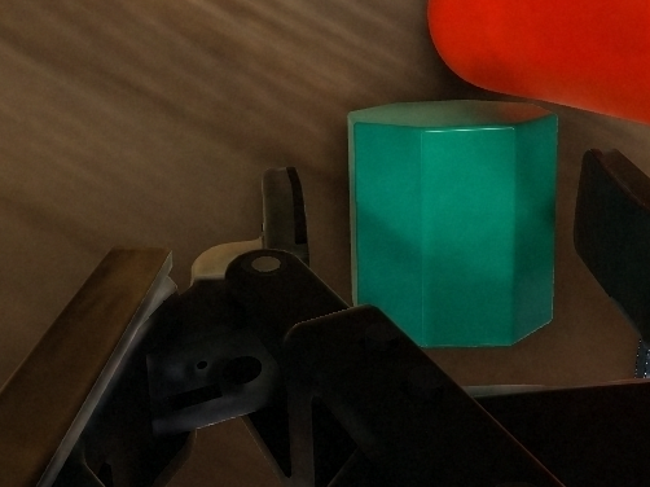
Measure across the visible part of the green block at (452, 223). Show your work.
Physical size ≈ 4.9 cm
Endpoints: (452, 100), (452, 346)
Apparent size = 346 - 100 = 246 px
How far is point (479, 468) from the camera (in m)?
0.077
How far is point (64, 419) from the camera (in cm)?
8.7
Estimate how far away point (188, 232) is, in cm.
18.6
